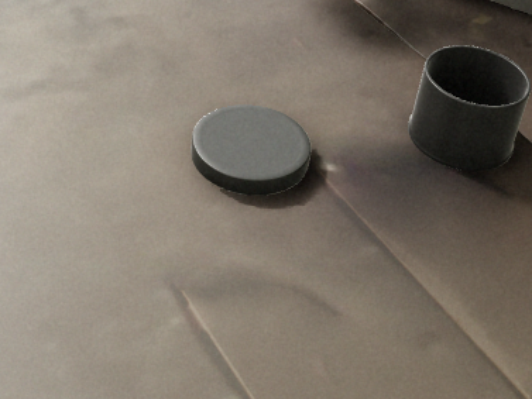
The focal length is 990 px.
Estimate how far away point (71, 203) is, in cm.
49.1
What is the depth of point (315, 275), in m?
0.467
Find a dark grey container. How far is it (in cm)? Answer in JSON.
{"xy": [480, 83], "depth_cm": 57.3}
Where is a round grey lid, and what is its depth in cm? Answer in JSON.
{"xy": [230, 155], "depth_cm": 51.6}
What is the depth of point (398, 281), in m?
0.469
